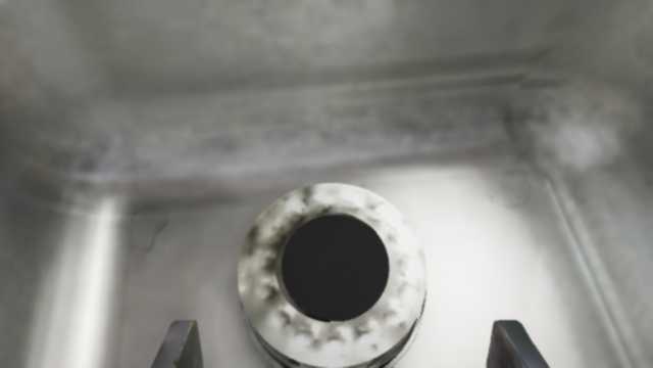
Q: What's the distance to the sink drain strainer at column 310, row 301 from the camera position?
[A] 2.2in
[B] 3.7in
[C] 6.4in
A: [C]
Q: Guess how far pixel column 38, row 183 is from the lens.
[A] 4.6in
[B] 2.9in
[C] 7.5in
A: [C]
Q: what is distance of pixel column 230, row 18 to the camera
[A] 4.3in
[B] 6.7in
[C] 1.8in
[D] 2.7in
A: [B]
